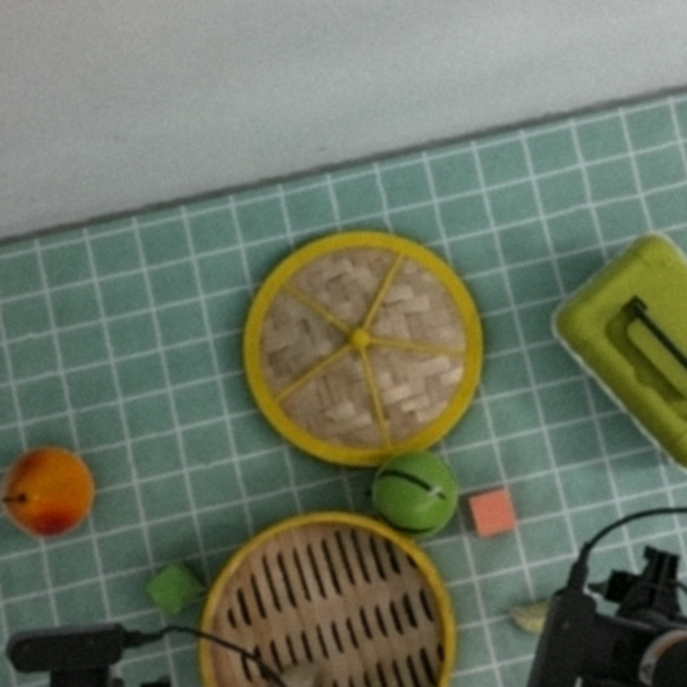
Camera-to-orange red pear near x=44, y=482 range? 103.3 cm
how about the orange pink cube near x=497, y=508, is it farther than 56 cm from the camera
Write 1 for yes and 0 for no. 1
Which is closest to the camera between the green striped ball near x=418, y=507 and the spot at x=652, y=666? the spot at x=652, y=666
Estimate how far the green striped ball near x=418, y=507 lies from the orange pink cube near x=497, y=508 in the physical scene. 7.8 cm
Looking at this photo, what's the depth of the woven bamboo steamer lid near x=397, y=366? 106.4 cm
